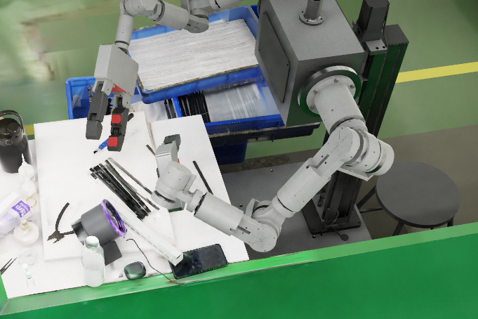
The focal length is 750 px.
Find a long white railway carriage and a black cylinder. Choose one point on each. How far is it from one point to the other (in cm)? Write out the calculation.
Long white railway carriage: at (161, 246), depth: about 215.8 cm
Black cylinder: at (90, 222), depth: about 209.2 cm
Difference across the image: about 21.1 cm
Depth difference = 215.8 - 209.2 = 6.6 cm
Straight-line distance = sqrt(difference across the image^2 + depth difference^2) = sqrt(21.1^2 + 6.6^2) = 22.1 cm
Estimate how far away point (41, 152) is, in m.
2.432
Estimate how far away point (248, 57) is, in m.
2.923
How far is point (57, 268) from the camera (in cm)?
217.4
